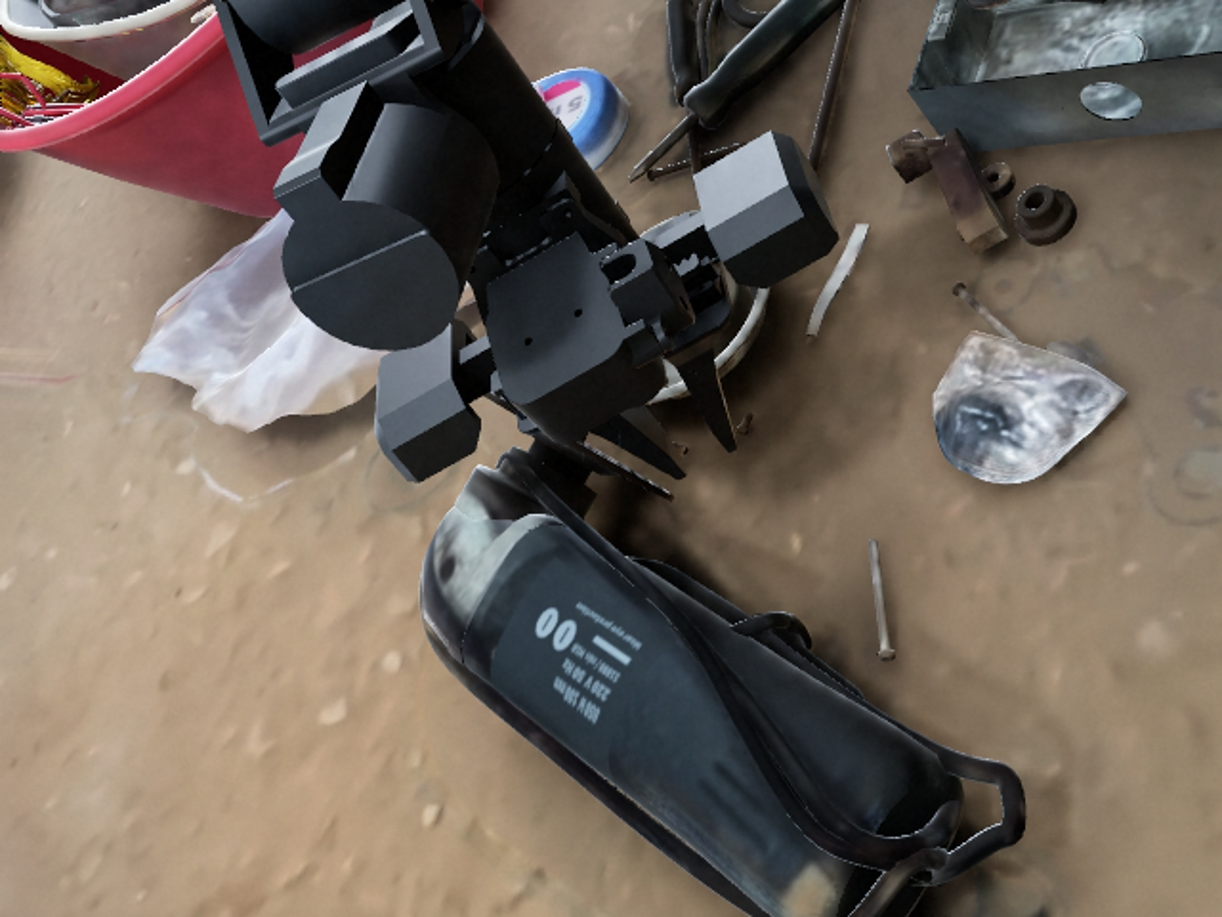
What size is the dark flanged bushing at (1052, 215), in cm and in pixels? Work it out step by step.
Real size ≈ 2.4 cm
Opposite edges: (1015, 215), (1076, 215)
Size in pixels = 1076 - 1015 = 61 px
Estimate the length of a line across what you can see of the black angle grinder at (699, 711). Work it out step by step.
Real size ≈ 9.7 cm
Opposite edges: (616, 815), (781, 611)
Size in pixels = sqrt((781 - 616)^2 + (815 - 611)^2) = 262 px
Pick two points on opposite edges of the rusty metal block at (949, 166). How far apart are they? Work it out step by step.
Real size ≈ 5.9 cm
Opposite edges: (914, 130), (1006, 225)
Size in pixels = sqrt((1006 - 914)^2 + (225 - 130)^2) = 132 px
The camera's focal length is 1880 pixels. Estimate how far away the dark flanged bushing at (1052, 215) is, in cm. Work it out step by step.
Depth = focal length * real size / size in pixels = 1880 * 2.4 / 61 = 74.0 cm
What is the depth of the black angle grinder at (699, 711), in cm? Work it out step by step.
Depth = focal length * real size / size in pixels = 1880 * 9.7 / 262 = 69.6 cm
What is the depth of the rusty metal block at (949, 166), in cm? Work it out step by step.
Depth = focal length * real size / size in pixels = 1880 * 5.9 / 132 = 84.0 cm
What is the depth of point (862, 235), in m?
0.833
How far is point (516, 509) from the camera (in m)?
0.773
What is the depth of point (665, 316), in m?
0.624
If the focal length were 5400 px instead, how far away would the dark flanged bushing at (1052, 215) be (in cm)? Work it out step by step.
Depth = focal length * real size / size in pixels = 5400 * 2.4 / 61 = 212.5 cm
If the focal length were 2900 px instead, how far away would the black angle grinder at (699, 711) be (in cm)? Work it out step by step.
Depth = focal length * real size / size in pixels = 2900 * 9.7 / 262 = 107.4 cm
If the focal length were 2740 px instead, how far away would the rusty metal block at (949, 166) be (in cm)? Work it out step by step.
Depth = focal length * real size / size in pixels = 2740 * 5.9 / 132 = 122.5 cm
